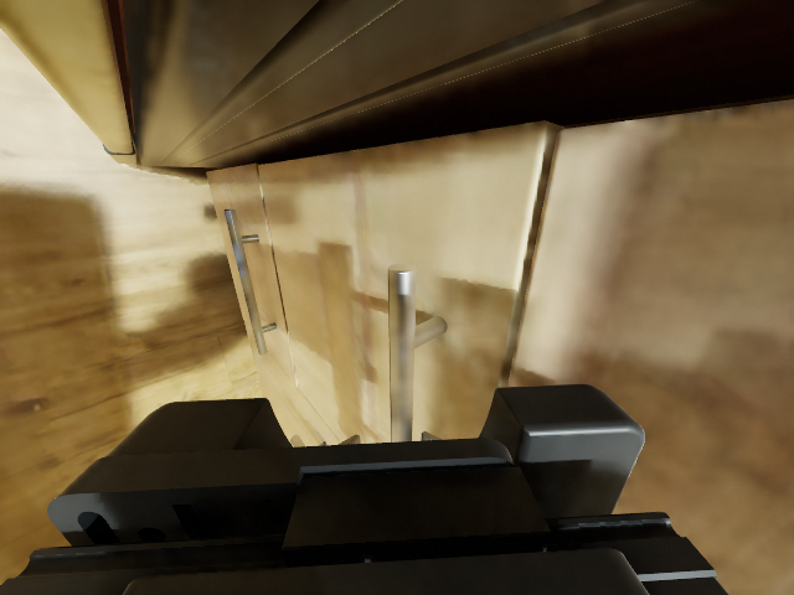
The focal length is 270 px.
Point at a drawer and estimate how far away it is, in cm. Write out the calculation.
Pixel: (261, 268)
Edge pixels: (234, 167), (264, 354)
Apparent size = sqrt((264 - 234)**2 + (354 - 167)**2) = 189 px
Physical size ~ 25.4 cm
Distance from the camera = focal length * physical size / apparent size = 270 * 25.4 / 189 = 36.3 cm
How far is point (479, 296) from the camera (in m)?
0.119
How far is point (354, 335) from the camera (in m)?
0.219
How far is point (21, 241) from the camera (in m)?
0.452
